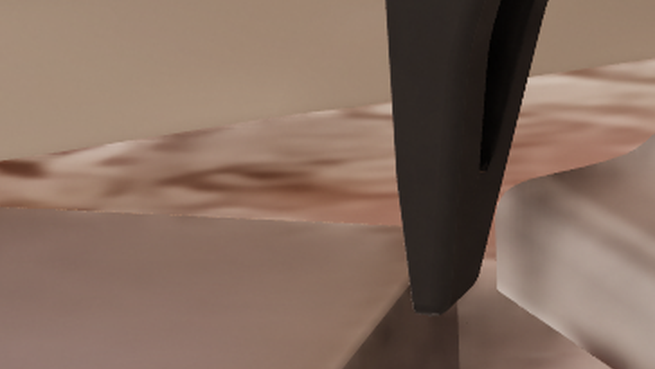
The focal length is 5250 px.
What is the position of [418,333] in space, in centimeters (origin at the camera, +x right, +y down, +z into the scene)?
(1.0, 1.7, 58.3)

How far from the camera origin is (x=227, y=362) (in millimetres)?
555

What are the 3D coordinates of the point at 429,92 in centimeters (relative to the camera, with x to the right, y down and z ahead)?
(1.0, -0.9, 53.5)

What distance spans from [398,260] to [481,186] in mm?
35

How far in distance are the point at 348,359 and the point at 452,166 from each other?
28 millimetres

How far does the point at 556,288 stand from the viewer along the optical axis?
57.2 centimetres

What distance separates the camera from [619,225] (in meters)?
0.57

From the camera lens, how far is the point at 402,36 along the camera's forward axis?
20.93 inches

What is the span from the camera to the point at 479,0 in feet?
1.73

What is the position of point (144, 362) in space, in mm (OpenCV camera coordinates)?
(-19, 19, 556)

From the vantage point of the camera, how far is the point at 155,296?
0.58m

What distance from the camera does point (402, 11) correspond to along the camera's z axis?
1.738ft

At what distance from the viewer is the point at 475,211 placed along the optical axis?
1.818 feet

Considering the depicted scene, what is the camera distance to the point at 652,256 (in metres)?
0.56
